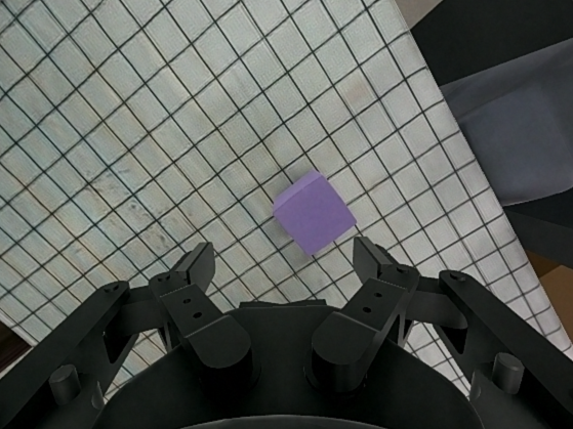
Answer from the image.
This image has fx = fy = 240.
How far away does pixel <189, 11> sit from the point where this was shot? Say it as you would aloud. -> Two hundred sixty-one millimetres.
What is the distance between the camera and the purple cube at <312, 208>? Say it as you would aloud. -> Two hundred sixty-two millimetres.
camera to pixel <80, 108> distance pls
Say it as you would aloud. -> Two hundred eighty-eight millimetres.
